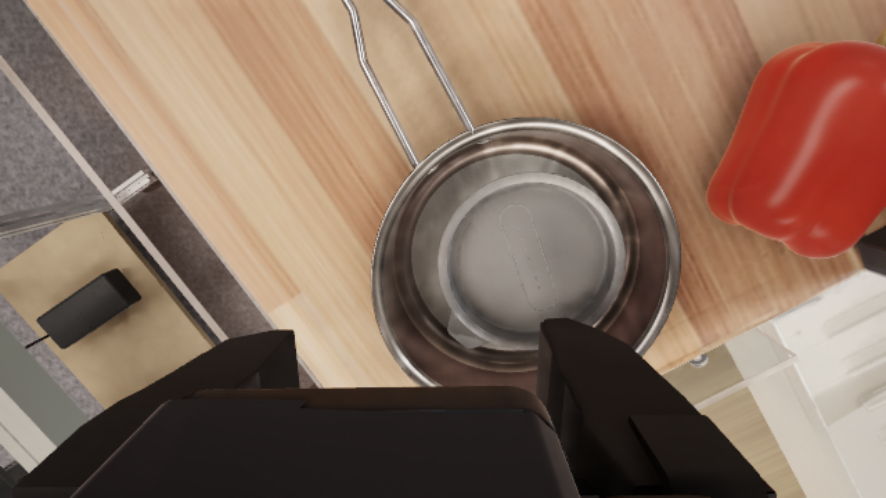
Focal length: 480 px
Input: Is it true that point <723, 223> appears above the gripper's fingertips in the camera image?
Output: Yes
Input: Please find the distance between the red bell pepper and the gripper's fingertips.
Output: 12.0cm
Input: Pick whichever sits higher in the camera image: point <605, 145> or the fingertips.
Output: Point <605, 145>
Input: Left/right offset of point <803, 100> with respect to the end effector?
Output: Right: 10.5cm
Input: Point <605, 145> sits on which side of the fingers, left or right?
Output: Right
